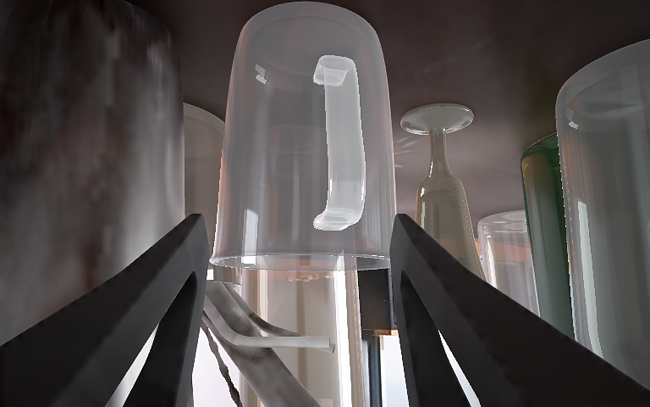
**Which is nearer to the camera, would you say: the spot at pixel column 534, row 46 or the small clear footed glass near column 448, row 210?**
The spot at pixel column 534, row 46 is nearer.

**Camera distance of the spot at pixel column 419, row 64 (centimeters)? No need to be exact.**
It's roughly 21 centimeters from the lens.

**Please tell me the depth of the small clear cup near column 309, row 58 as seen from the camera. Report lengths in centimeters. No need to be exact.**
Around 15 centimeters.

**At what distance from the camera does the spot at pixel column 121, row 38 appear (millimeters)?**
Looks like 153 millimeters.

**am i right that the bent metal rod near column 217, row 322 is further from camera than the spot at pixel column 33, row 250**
Yep.

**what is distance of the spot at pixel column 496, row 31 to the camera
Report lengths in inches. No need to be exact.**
Close to 7 inches.

